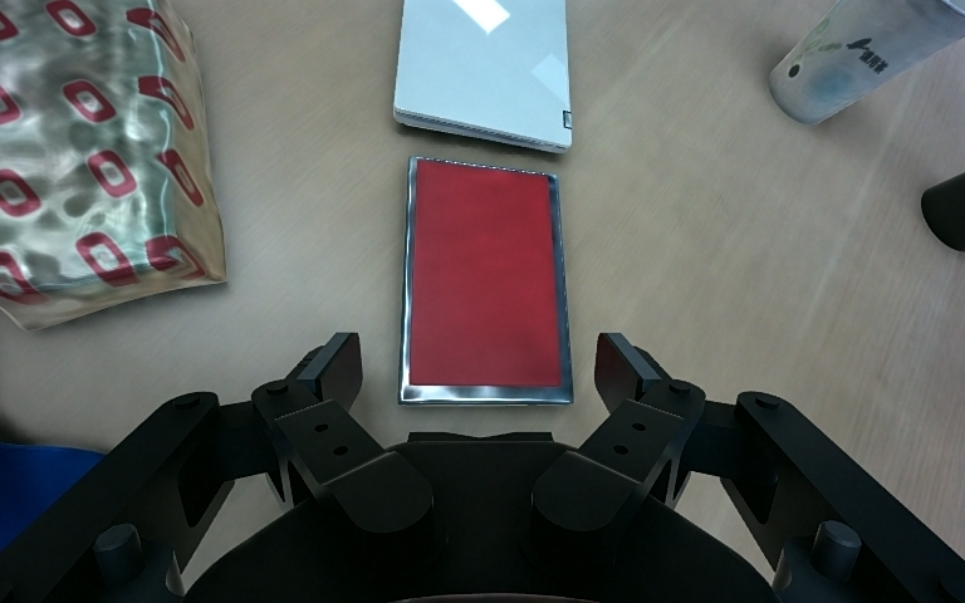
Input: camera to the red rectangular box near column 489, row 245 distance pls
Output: 205 millimetres, roughly.
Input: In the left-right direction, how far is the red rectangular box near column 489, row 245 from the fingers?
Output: For the red rectangular box near column 489, row 245: 6 millimetres to the right.
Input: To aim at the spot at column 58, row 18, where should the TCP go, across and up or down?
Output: That's 170 millimetres to the left and 123 millimetres up.
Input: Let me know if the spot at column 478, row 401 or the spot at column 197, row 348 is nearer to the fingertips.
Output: Nearer: the spot at column 478, row 401
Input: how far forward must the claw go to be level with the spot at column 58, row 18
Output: Around 55 millimetres to go.
